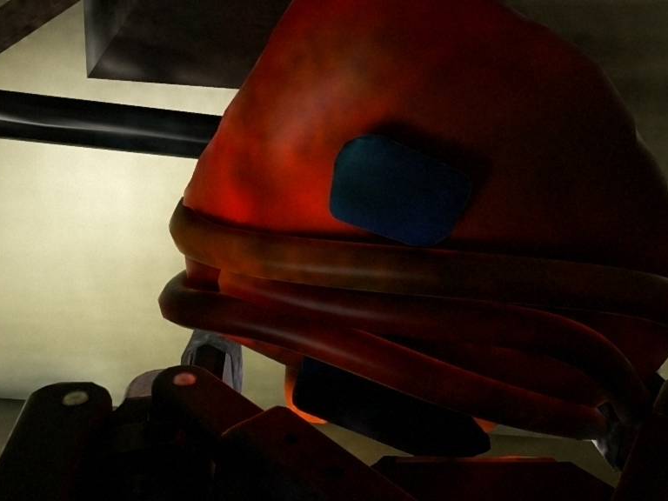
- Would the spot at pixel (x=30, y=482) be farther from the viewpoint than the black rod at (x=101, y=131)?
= nope
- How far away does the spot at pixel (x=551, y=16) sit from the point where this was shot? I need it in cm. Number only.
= 20.7
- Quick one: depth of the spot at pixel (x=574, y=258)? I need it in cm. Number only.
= 8.9
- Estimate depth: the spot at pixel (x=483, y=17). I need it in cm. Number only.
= 7.3
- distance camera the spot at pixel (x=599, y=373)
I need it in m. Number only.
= 0.093
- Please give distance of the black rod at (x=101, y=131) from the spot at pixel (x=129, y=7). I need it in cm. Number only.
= 2.5
